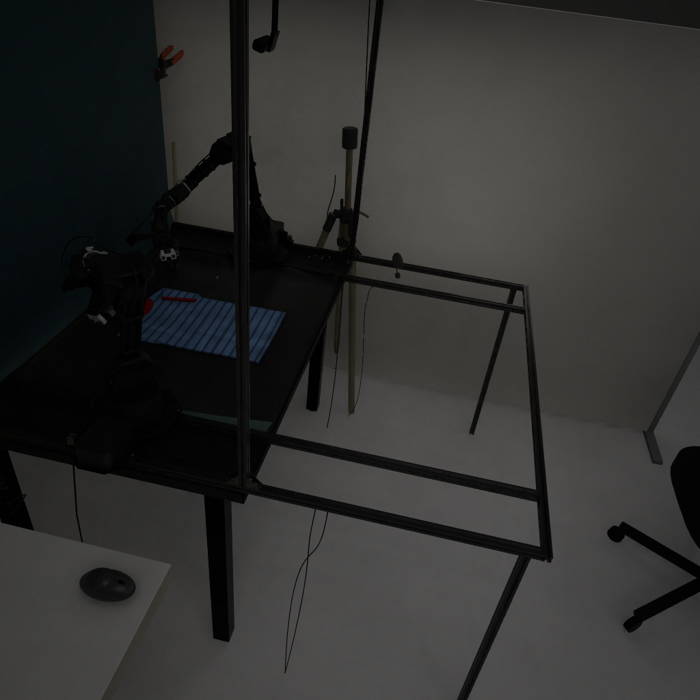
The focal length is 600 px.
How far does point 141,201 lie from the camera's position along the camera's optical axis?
6.858ft

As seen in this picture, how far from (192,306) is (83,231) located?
38.4 centimetres

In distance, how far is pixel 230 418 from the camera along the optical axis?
1502 millimetres

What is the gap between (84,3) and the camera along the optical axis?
5.209 feet

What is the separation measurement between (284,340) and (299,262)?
0.514 m

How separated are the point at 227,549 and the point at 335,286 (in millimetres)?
978

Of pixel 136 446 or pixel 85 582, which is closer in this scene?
pixel 85 582

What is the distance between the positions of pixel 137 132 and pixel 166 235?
1.368 ft

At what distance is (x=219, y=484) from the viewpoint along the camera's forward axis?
52.01 inches

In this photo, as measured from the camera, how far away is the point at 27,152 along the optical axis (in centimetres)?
148.5

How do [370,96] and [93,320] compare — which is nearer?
[93,320]

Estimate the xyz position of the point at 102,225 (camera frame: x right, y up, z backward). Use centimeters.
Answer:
(-78.0, 39.1, -188.2)

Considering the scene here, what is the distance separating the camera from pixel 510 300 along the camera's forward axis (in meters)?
2.242

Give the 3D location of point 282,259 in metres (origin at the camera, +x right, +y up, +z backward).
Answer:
(-0.244, 0.329, -2.166)

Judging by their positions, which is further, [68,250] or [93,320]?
[68,250]

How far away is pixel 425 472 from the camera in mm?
1393

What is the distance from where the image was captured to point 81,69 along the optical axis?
1.630 metres

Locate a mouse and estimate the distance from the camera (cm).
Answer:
[124, 587], 109.1 cm
